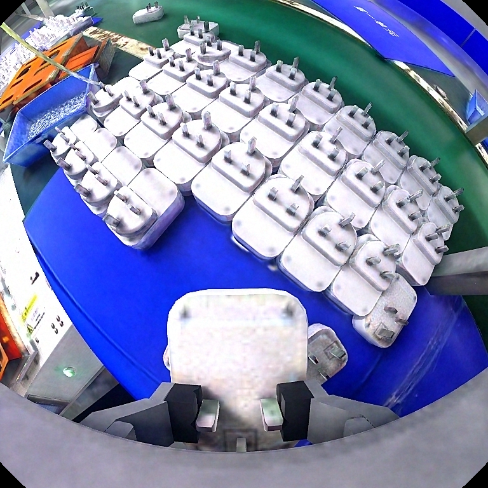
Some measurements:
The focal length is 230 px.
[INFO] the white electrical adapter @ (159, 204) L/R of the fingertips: Left.
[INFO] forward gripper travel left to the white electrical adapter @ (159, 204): 12.2 cm.
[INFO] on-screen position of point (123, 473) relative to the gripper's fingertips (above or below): Below.
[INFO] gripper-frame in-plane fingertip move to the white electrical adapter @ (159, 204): Left: 8.0 cm, up: 11.9 cm.
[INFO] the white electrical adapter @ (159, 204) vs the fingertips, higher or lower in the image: Higher.
